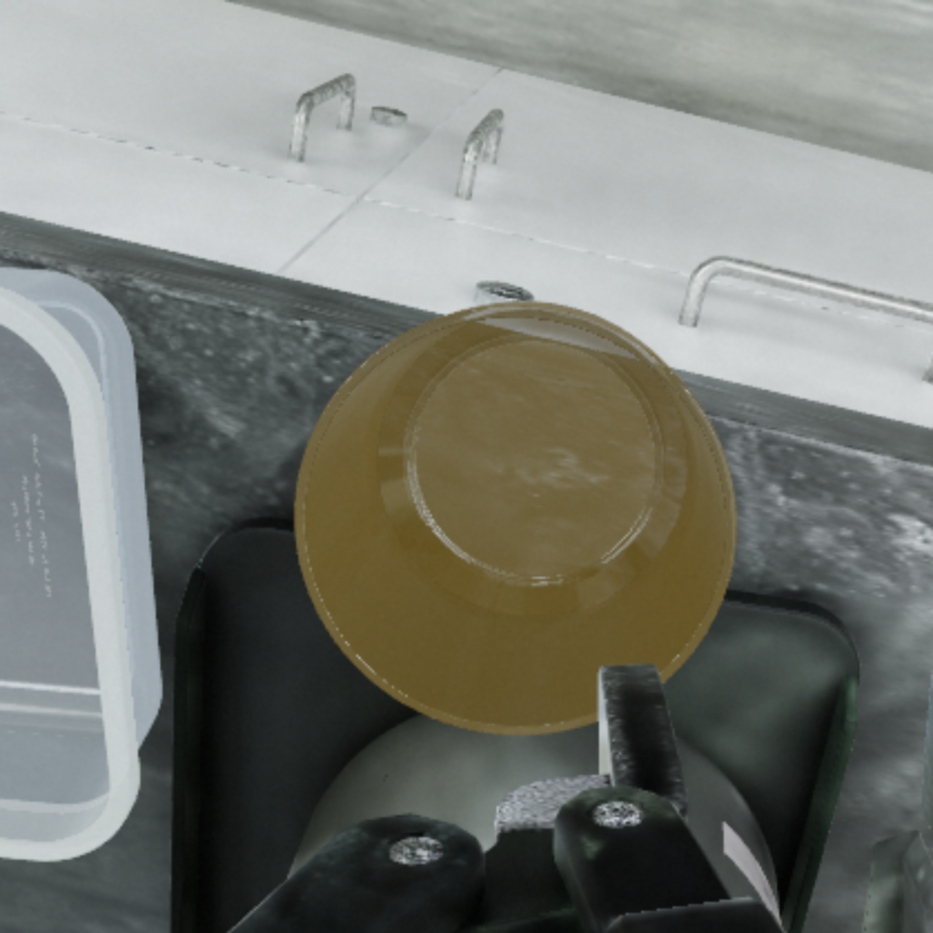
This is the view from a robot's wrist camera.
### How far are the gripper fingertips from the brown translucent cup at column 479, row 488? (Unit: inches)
9.6 inches away.

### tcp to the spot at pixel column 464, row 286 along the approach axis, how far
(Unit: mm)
About 354 millimetres along the axis.

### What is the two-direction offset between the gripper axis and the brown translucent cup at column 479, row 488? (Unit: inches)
Move the gripper 2.0 inches to the left and 1.2 inches down.

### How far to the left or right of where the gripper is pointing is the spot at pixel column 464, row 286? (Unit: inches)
Looks like 2.5 inches to the left.

